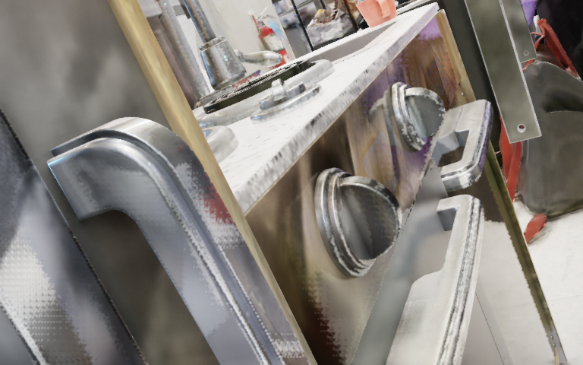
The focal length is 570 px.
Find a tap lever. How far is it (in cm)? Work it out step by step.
Pixel: (253, 60)
Opposite edges: (239, 57), (282, 59)
Size in the image = sqrt((282 - 239)^2 + (59 - 57)^2) = 43 px
Physical size ≈ 5.8 cm
Distance = focal length * physical size / size in the image = 570 * 5.8 / 43 = 76.9 cm
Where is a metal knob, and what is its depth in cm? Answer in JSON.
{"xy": [418, 110], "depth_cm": 44.0}
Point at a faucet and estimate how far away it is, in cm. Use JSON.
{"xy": [190, 9], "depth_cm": 69.9}
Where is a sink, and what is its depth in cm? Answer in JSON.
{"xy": [357, 46], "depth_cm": 76.5}
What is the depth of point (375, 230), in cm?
27.9
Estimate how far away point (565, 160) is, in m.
1.216
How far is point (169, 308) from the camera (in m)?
0.169
